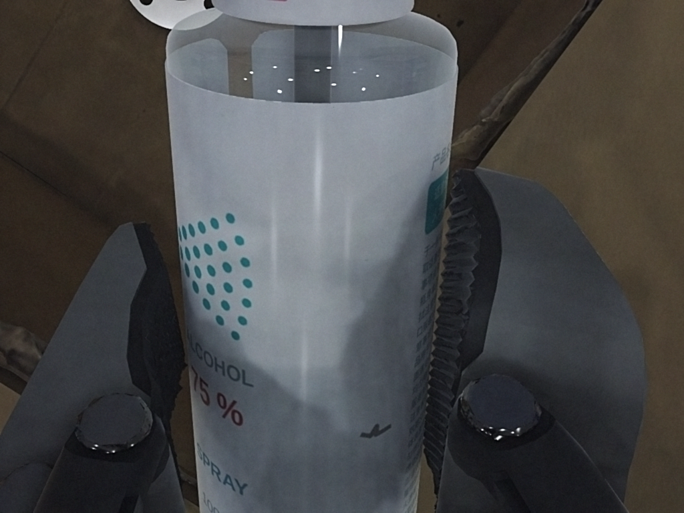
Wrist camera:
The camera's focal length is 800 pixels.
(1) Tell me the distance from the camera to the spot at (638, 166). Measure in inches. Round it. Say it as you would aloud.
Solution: nine inches
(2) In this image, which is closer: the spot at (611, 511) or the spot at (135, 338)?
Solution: the spot at (611, 511)
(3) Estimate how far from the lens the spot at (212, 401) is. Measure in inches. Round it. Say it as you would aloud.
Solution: five inches
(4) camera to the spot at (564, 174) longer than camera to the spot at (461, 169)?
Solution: yep
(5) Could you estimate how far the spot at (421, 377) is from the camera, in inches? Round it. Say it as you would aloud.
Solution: five inches
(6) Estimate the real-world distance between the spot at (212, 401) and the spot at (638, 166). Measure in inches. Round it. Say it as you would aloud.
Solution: six inches
